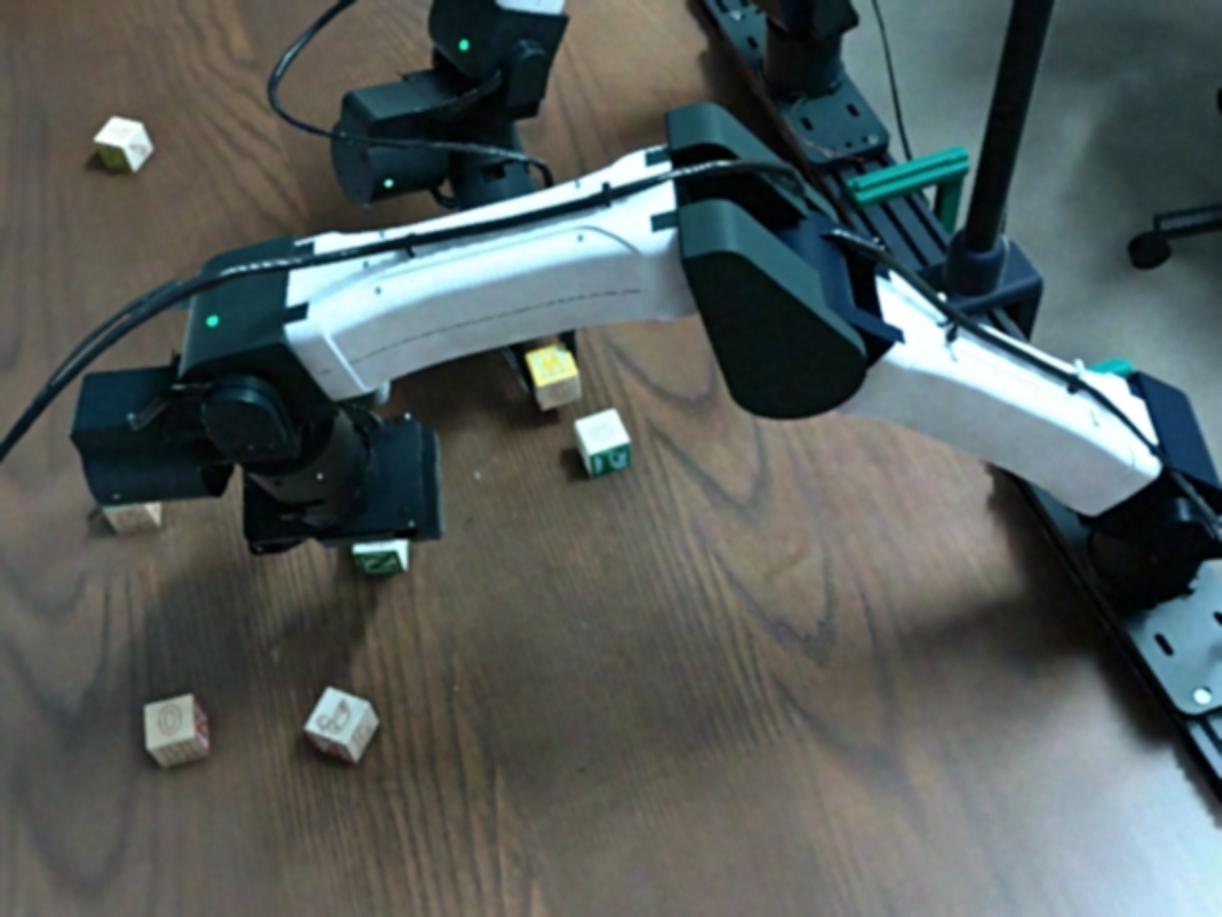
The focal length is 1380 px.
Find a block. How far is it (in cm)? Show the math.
Location: (552, 377)
Edge pixels: (545, 350), (563, 403)
Size in the image = √((563 − 545)² + (403 − 350)²) = 56 px
Actual size ≈ 3.9 cm
Depth = focal length × actual size / size in the image = 1380 × 3.9 / 56 = 96.1 cm
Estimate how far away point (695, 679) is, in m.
0.871
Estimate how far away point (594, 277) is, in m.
0.593
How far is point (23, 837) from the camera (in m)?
0.843
